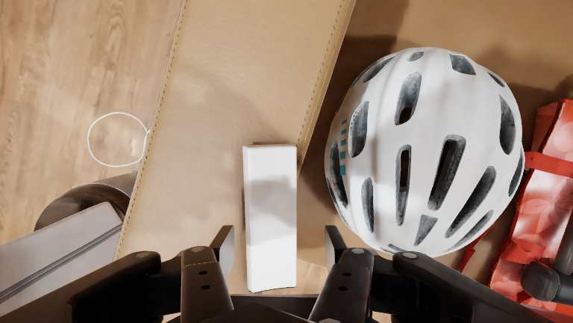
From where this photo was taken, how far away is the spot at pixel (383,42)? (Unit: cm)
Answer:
41 cm
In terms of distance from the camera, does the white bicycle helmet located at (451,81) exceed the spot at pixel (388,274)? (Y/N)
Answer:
Y
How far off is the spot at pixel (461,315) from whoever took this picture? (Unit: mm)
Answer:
86 mm
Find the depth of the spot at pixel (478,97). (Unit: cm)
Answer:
29 cm
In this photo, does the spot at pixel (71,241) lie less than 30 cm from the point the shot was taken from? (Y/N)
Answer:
N
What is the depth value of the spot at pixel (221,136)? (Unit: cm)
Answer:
19 cm
